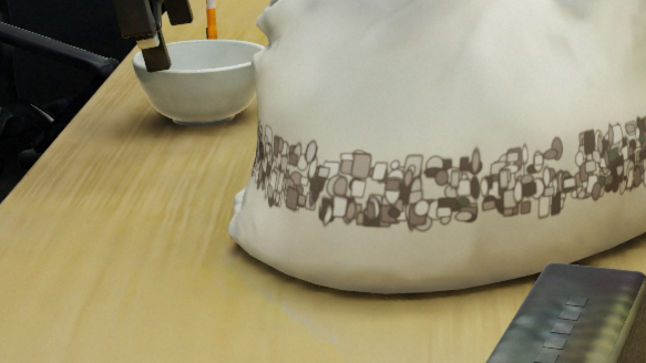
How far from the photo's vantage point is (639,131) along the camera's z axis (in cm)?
98.6

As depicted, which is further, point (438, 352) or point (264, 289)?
point (264, 289)

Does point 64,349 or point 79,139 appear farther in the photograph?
point 79,139

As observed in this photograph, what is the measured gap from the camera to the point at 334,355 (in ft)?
2.88

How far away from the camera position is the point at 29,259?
1046mm

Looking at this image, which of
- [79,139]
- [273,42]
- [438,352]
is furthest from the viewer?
[79,139]

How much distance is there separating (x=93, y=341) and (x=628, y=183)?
1.236ft

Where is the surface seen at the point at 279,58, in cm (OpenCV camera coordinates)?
(-3.0, -8.5, 99.2)

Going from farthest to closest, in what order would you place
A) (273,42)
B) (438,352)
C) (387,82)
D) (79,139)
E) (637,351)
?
1. (79,139)
2. (273,42)
3. (387,82)
4. (438,352)
5. (637,351)

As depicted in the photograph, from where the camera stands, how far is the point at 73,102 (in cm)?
212.1

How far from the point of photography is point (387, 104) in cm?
93.4

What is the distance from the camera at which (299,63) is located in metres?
0.98

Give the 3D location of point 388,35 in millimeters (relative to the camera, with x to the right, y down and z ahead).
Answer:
(43, -95, 946)

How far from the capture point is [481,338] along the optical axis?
895 mm

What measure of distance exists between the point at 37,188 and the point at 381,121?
15.21 inches

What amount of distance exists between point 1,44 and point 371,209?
1.46 m

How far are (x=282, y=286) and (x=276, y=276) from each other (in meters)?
0.02

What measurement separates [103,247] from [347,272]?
8.42 inches

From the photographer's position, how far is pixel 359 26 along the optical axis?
0.96 metres

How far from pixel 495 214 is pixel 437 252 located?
4.5cm

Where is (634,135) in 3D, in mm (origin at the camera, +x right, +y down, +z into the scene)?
(211, -31, 982)

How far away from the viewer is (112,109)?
1429 mm

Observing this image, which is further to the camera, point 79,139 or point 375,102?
point 79,139
